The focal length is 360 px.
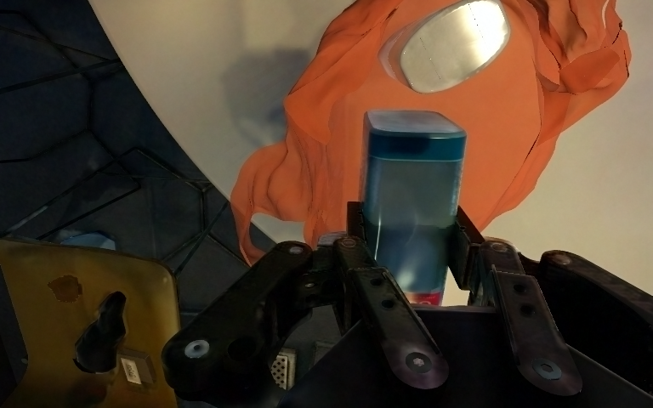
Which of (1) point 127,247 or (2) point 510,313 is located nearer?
(2) point 510,313

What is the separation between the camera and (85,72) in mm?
1340

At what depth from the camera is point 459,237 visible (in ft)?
0.47

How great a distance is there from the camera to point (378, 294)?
9.3 cm

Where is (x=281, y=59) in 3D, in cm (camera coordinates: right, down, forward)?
(-3.3, -10.7, 26.7)

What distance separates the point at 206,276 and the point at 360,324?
1.69 metres

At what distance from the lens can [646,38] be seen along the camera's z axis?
0.819 ft

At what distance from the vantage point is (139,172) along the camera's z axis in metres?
1.48

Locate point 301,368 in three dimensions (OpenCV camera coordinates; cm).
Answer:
(-12.7, 83.4, 183.6)

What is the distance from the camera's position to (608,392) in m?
0.07

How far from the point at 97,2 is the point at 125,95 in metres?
1.28

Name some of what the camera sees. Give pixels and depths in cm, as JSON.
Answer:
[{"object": "yellow seat", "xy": [160, 311], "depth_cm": 79.5}, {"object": "small box", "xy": [133, 359], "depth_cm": 85.2}]

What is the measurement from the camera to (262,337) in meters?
0.08

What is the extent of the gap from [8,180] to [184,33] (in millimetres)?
1789

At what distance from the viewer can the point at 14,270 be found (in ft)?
2.68

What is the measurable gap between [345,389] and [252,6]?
0.26 m

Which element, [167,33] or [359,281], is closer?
[359,281]

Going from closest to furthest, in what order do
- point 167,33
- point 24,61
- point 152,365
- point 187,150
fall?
point 167,33
point 187,150
point 152,365
point 24,61
